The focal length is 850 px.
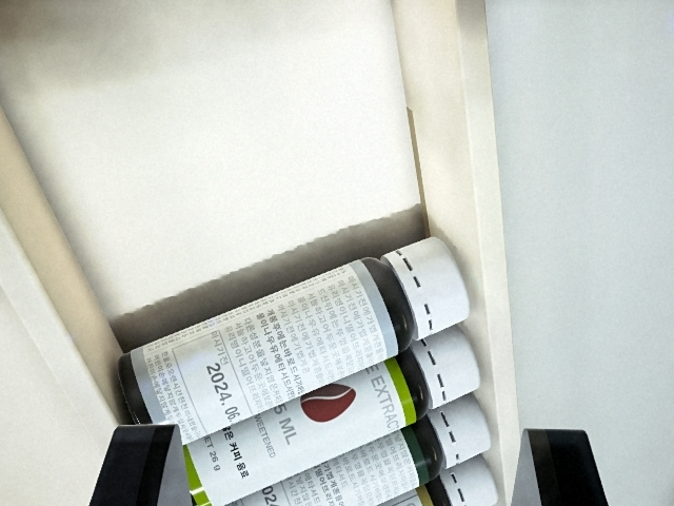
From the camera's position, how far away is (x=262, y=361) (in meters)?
0.18

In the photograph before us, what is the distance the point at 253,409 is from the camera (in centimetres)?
18.6

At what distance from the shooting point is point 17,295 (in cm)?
15.1

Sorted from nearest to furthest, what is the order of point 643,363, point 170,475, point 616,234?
point 170,475
point 616,234
point 643,363

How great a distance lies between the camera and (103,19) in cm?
15.6

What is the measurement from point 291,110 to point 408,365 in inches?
2.63

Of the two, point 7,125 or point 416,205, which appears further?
point 416,205

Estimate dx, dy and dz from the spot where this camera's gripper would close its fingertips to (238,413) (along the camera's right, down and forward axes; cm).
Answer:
(-2.3, 0.8, 8.0)

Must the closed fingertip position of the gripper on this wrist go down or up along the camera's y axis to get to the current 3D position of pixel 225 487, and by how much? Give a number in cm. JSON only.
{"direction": "down", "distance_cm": 2.7}

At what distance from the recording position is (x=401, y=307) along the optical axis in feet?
0.61

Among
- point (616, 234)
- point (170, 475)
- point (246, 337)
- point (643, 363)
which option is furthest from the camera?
point (643, 363)

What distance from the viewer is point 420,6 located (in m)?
0.16

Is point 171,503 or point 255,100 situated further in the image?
point 255,100

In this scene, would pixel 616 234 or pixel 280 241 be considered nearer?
pixel 280 241

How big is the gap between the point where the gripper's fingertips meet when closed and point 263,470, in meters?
0.10

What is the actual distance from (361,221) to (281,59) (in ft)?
0.15

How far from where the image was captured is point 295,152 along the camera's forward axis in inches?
7.22

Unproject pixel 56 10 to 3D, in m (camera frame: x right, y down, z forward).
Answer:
(-0.050, -0.043, 0.152)

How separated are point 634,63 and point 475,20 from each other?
69 millimetres

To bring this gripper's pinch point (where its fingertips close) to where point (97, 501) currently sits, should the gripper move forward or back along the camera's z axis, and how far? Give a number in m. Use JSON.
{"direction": "back", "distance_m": 0.017}

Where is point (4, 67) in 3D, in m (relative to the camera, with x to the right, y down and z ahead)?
(-0.060, -0.033, 0.154)

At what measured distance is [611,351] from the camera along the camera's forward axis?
25.8 centimetres

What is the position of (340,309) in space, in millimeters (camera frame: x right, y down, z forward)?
(1, 12, 185)

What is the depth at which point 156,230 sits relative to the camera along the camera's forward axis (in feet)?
0.60

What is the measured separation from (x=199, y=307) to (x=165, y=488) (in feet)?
0.35

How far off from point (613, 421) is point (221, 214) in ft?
0.53
